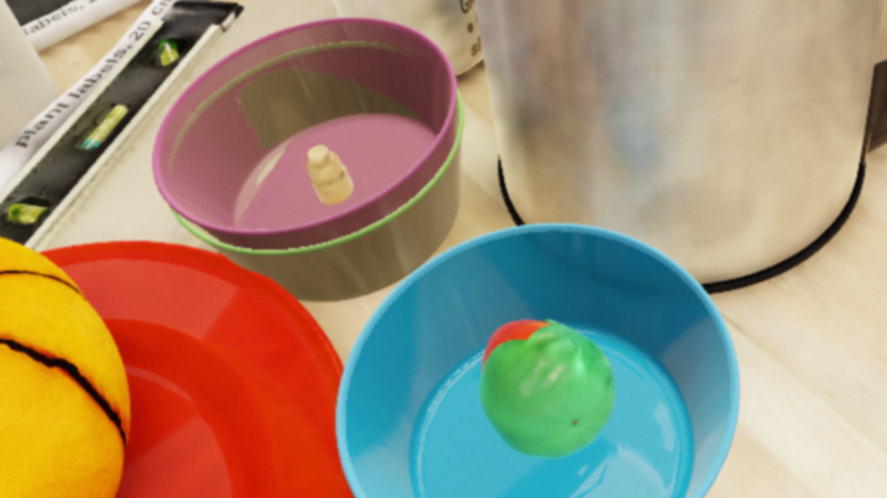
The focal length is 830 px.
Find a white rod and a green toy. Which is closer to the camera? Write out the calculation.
White rod: at (71, 16), depth: about 48.3 cm
Green toy: at (547, 371), depth: about 24.6 cm
Comparison: 24.6 < 48.3
Answer: green toy
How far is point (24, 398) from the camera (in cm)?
22.5
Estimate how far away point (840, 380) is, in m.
0.281
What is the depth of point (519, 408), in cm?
24.5
